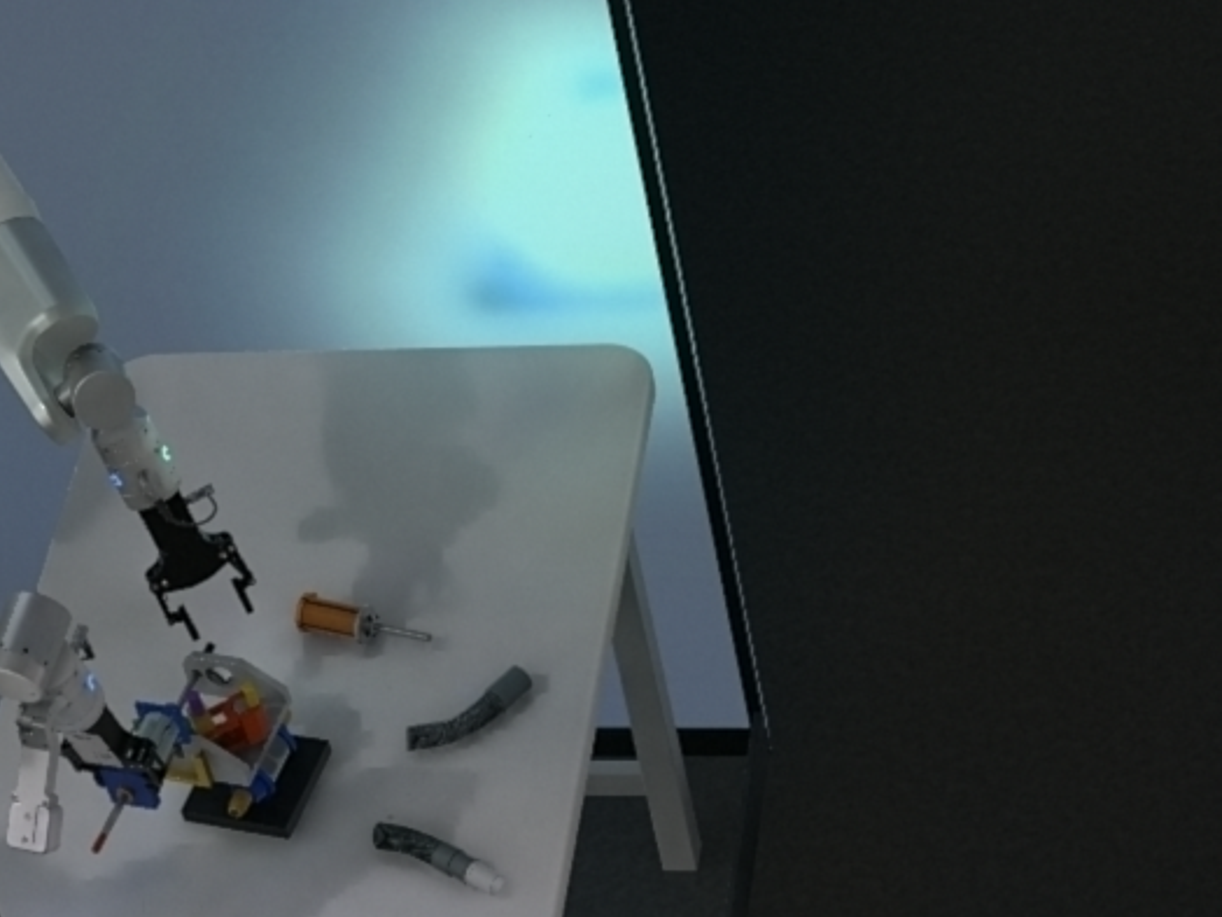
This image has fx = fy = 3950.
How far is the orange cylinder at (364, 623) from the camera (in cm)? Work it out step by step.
Physical span ≈ 13.9 cm
Edge pixels: (296, 610), (430, 636)
Apparent span = √((430 − 296)² + (636 − 610)²) = 136 px
Depth = focal length × physical span ÷ apparent span = 3950 × 13.9 ÷ 136 = 403.7 cm
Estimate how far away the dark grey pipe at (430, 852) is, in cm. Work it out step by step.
Physical span ≈ 13.6 cm
Edge pixels: (373, 829), (503, 882)
Apparent span = √((503 − 373)² + (882 − 829)²) = 140 px
Depth = focal length × physical span ÷ apparent span = 3950 × 13.6 ÷ 140 = 383.7 cm
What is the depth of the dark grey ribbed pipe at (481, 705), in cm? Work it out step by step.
Physical span ≈ 13.8 cm
Edge pixels: (406, 748), (531, 677)
Apparent span = √((531 − 406)² + (748 − 677)²) = 144 px
Depth = focal length × physical span ÷ apparent span = 3950 × 13.8 ÷ 144 = 378.5 cm
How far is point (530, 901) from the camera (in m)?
3.584
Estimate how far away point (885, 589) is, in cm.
478.9
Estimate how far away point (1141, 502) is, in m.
4.805
